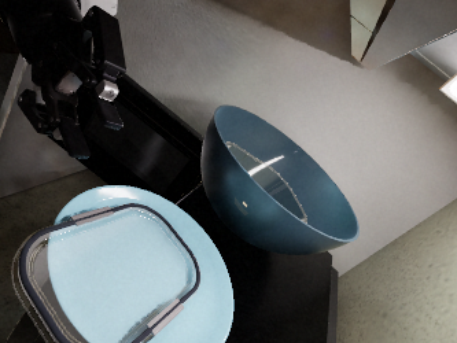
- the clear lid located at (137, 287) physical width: 13.4 cm.
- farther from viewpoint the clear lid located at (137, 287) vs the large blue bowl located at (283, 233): The large blue bowl.
